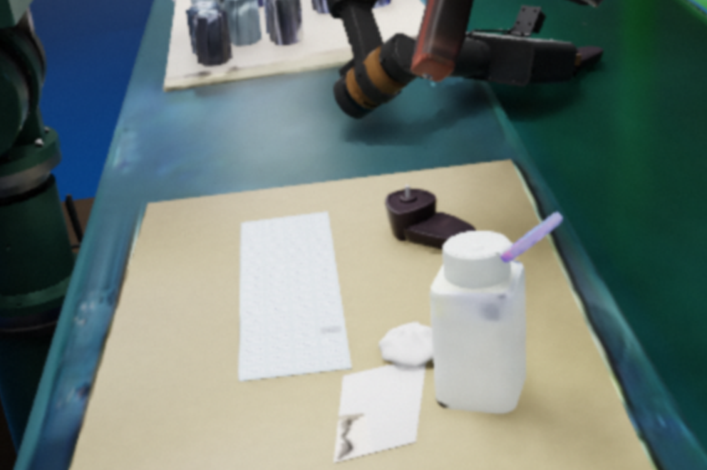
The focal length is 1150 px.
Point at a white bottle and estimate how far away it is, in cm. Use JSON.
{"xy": [466, 348], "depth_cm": 76.8}
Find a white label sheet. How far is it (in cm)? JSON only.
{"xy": [294, 300], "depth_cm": 97.4}
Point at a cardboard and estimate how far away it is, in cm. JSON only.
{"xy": [232, 77], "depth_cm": 155.3}
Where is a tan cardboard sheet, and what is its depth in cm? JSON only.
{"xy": [278, 432], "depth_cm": 81.0}
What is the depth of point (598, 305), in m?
0.903
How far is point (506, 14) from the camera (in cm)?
168.1
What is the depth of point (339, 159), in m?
1.253
